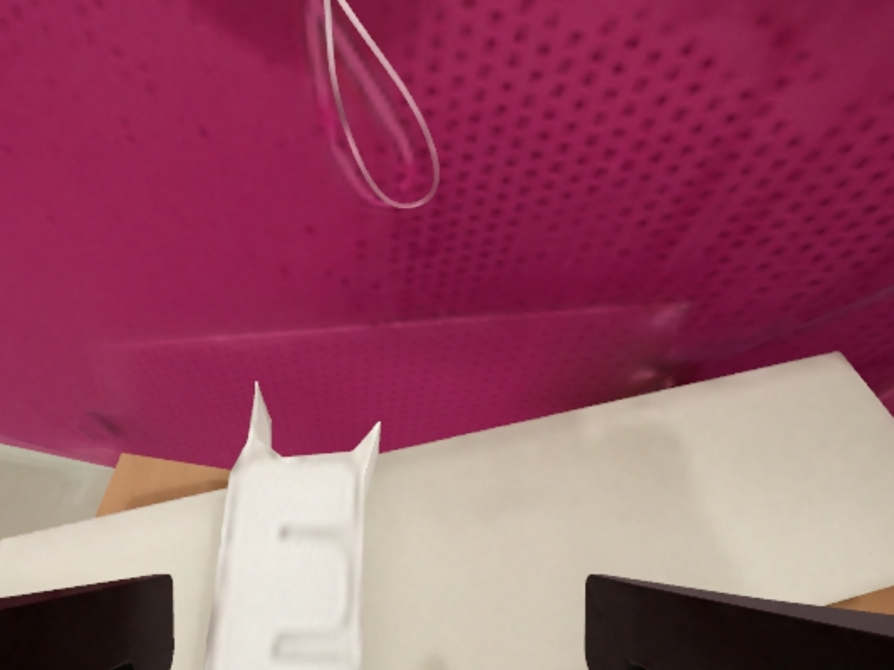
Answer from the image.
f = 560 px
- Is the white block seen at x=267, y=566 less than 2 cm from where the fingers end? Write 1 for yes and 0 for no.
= 0
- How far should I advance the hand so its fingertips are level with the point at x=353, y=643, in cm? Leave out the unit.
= 2.7
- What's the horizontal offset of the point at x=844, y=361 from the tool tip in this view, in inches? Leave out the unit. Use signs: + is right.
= 6.1
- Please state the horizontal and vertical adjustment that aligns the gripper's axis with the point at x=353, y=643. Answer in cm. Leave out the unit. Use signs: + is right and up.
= -0.5, -2.1
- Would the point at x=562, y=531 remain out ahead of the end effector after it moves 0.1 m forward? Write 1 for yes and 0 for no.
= 0
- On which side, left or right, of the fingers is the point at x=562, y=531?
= right
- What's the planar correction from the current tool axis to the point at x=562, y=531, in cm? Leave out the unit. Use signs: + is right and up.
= 5.1, -1.2
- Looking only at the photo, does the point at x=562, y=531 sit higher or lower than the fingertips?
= higher
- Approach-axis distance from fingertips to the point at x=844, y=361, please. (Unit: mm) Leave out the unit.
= 97
